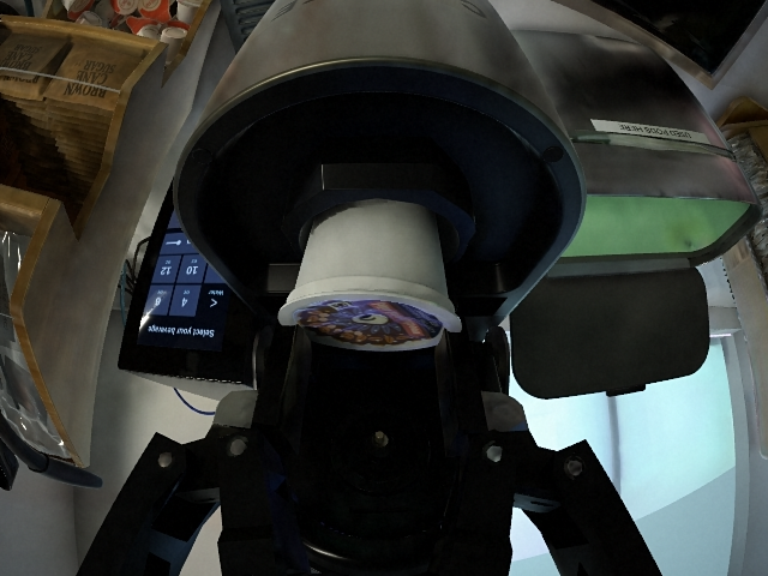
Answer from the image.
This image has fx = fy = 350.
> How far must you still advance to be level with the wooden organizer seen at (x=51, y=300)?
0.3 in.
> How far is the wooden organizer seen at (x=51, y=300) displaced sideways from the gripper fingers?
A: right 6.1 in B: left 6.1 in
B
